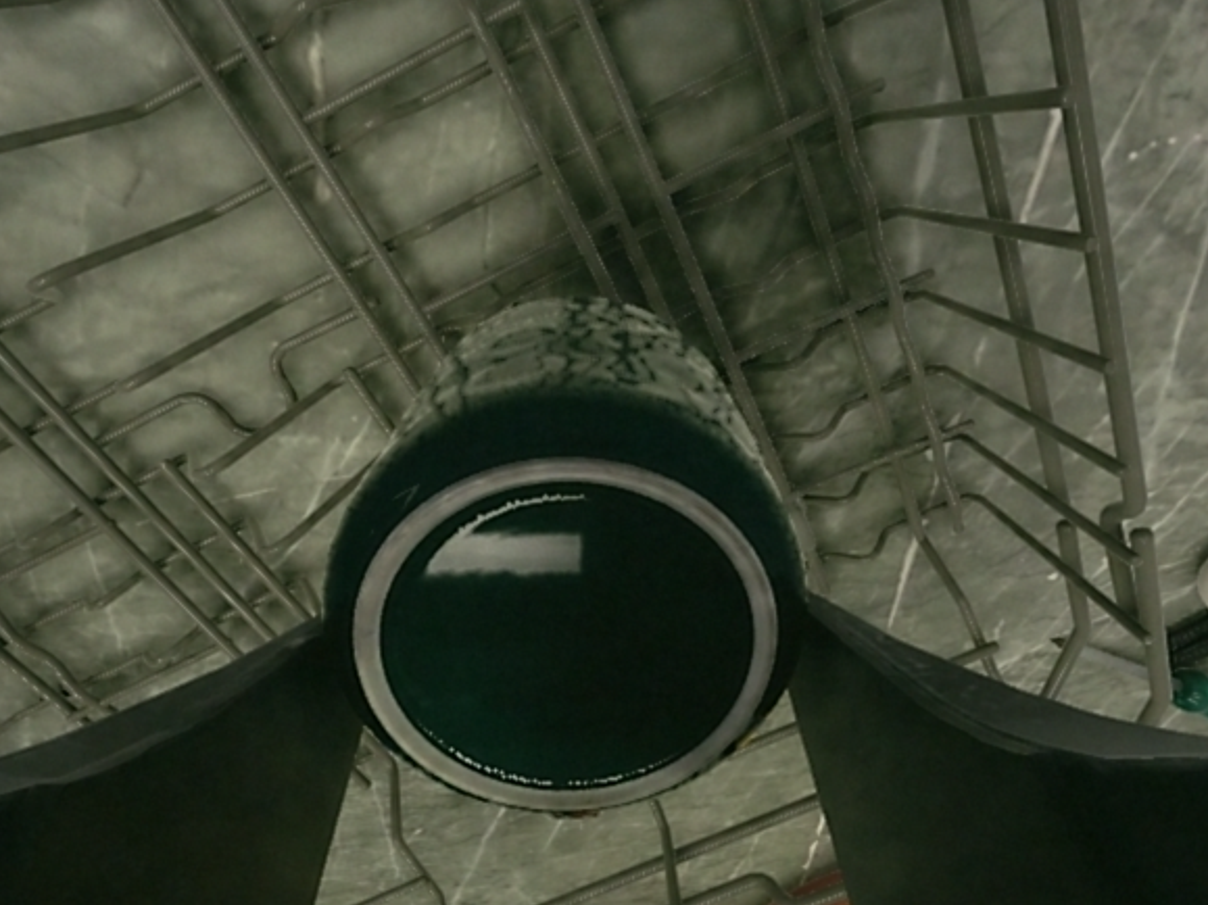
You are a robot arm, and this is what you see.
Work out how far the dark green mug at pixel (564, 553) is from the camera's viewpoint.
Around 10.8 centimetres.
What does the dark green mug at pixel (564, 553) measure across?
Close to 7.8 centimetres.
